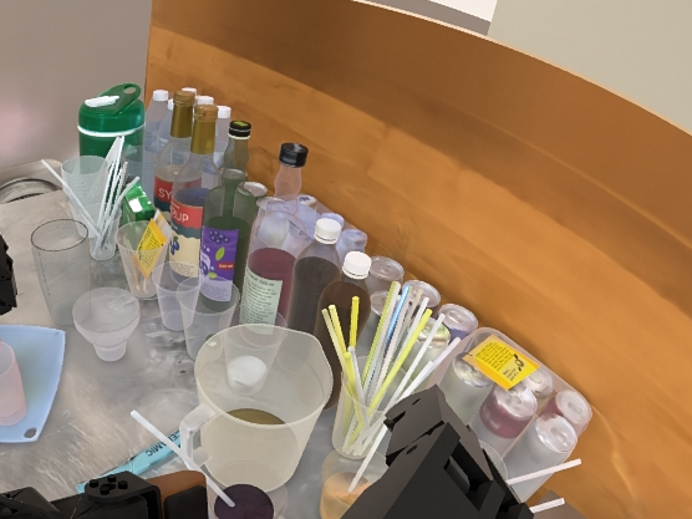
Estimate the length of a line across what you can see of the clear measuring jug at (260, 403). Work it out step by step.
Actual size: about 11.4 cm
Edge pixels: (196, 388), (318, 417)
Apparent size = sqrt((318 - 196)^2 + (417 - 388)^2) = 125 px
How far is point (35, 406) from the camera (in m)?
0.498
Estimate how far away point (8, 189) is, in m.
1.399
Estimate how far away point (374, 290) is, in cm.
61.2
